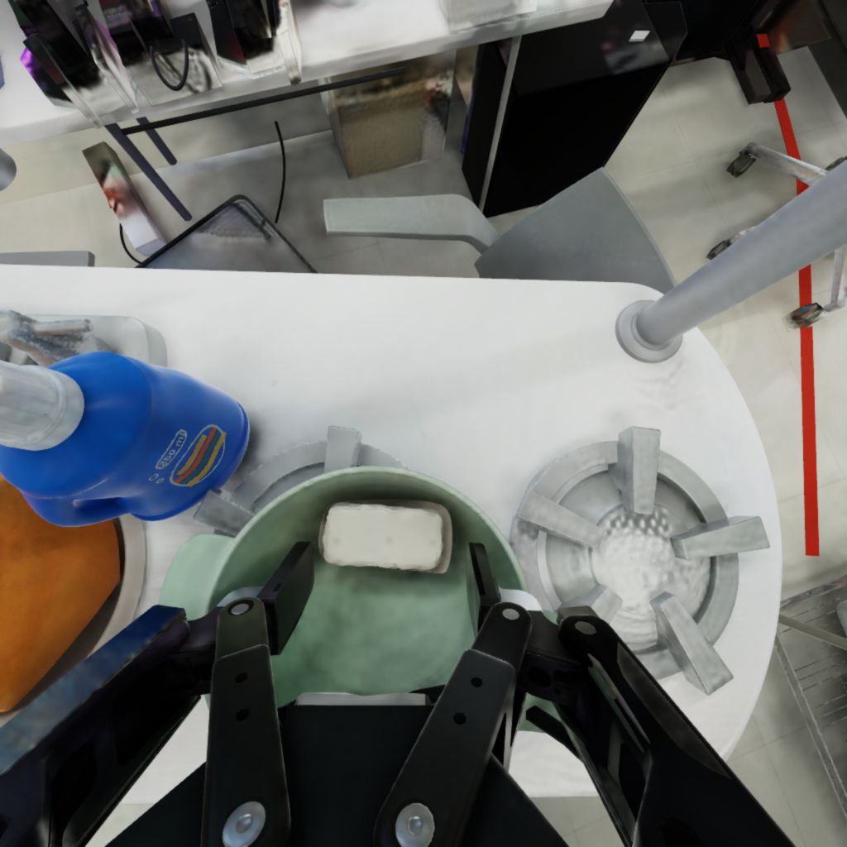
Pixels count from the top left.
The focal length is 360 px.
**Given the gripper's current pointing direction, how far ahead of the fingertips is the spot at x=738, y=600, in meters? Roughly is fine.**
About 0.05 m.

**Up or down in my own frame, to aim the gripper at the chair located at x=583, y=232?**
Up.

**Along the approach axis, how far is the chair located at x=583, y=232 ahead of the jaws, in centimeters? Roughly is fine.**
About 29 cm.

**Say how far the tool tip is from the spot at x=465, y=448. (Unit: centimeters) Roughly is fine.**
About 9 cm.

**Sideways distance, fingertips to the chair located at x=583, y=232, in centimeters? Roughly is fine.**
Right: 19 cm.

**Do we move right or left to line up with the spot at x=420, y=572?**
Right.

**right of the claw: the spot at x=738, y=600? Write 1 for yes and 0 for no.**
1

